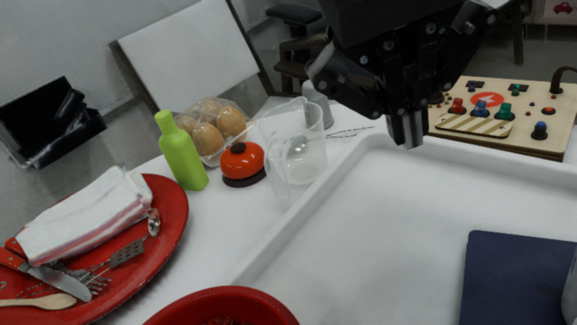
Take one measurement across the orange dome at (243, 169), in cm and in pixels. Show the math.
Actual span ~ 6.2 cm
Opposite edges: (239, 142), (246, 186)
Span in the image = sqrt((246 - 239)**2 + (186 - 142)**2) = 45 px
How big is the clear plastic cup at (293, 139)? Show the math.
Actual span ~ 10.8 cm
Opposite edges: (286, 103), (302, 184)
Span in the image = sqrt((302 - 286)**2 + (184 - 103)**2) = 83 px
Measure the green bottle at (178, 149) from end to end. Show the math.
Actual span ~ 12.2 cm
Opposite edges: (159, 111), (199, 191)
Span in the image = sqrt((199 - 159)**2 + (191 - 111)**2) = 89 px
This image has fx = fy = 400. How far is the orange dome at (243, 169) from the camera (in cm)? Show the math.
Depth = focal length * actual span / span in the image = 400 * 6.2 / 45 = 55.1 cm
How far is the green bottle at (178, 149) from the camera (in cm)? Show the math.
Depth = focal length * actual span / span in the image = 400 * 12.2 / 89 = 54.8 cm
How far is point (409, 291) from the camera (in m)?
0.358
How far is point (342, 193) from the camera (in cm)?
48.1
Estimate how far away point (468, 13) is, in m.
0.249
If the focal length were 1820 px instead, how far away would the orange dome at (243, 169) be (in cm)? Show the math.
Depth = focal length * actual span / span in the image = 1820 * 6.2 / 45 = 250.8 cm
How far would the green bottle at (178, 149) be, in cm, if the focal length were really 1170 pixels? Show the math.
Depth = focal length * actual span / span in the image = 1170 * 12.2 / 89 = 160.4 cm
